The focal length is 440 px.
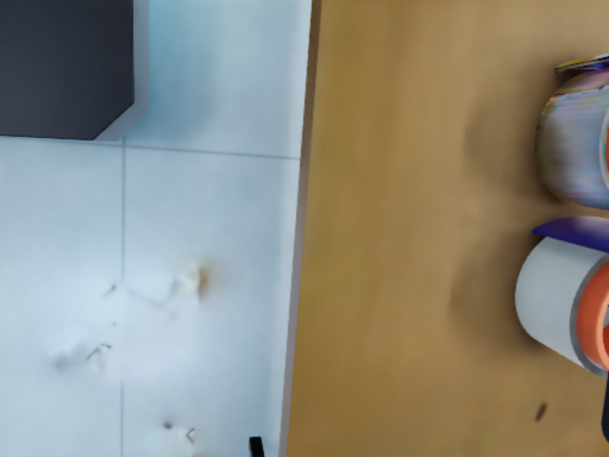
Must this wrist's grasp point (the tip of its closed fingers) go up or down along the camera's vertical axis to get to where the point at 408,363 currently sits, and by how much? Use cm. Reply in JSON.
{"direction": "down", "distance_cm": 6.0}

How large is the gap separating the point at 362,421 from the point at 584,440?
0.591 feet

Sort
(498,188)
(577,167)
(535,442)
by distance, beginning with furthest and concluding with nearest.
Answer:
(535,442) > (498,188) > (577,167)

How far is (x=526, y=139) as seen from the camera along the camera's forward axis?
0.273m

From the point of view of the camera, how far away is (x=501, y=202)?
0.910ft

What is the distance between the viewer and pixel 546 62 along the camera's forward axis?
267 millimetres

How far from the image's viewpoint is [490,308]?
290 mm

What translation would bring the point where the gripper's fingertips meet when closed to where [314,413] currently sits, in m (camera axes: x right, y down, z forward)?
(0.008, 0.089, 0.205)

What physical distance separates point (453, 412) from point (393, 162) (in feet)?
0.572

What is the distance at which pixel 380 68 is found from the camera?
245 millimetres

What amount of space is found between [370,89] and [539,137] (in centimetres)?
11.1

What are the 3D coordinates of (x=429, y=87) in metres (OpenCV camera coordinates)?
(0.072, -0.081, 0.254)

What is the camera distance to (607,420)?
0.071 meters

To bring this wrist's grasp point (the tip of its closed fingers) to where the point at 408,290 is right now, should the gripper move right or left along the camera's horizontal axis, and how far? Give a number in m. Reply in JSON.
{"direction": "right", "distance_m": 0.066}

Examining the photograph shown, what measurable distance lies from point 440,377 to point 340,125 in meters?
0.176

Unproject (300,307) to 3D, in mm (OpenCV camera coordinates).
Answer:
(-2, 47, 261)

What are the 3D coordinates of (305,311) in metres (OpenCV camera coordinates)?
(0.000, 0.049, 0.262)

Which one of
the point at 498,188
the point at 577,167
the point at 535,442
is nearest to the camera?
the point at 577,167

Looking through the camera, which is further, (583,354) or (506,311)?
(506,311)

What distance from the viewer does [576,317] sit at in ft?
0.817

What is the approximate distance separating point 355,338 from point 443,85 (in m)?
0.159

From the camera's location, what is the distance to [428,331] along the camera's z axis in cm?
28.3

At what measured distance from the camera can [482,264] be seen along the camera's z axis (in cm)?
28.3

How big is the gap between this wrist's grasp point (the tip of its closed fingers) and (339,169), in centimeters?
19.0

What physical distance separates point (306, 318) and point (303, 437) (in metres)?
0.079

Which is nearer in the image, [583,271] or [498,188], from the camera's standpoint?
[583,271]

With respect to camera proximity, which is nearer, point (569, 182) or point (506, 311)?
point (569, 182)
